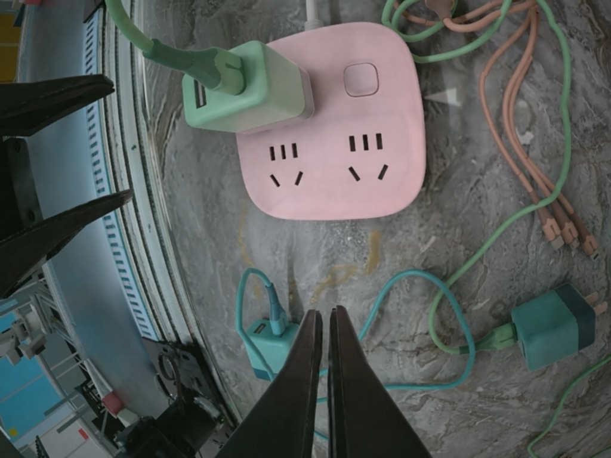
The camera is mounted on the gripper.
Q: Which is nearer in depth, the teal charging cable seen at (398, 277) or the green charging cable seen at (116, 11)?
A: That's the green charging cable.
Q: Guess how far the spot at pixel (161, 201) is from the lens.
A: Depth: 227 mm.
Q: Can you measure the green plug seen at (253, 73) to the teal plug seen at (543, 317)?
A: Just about 184 mm.
